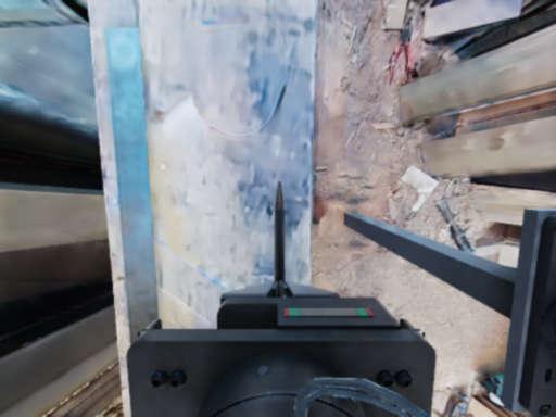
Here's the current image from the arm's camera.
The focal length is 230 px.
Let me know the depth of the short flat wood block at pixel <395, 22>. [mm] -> 739 mm
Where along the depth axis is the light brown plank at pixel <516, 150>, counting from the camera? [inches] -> 24.9 in
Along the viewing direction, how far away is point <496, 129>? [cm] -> 64.3 cm
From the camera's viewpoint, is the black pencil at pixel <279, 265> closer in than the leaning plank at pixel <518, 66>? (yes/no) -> Yes
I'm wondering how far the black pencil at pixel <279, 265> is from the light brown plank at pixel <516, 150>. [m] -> 0.814 m
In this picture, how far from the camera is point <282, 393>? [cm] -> 6.2 cm
